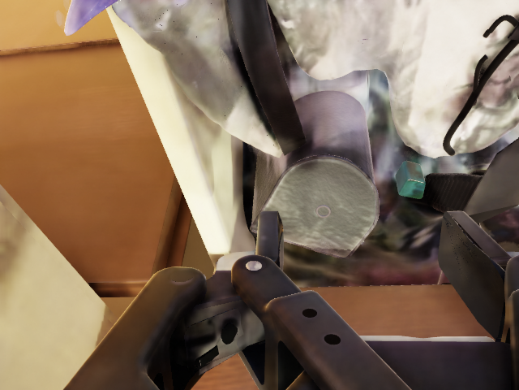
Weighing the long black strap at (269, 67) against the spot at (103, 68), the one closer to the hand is the long black strap at (269, 67).
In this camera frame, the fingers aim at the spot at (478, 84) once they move up.
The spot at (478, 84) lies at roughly 20.5 centimetres from the camera.
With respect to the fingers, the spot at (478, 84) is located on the right.
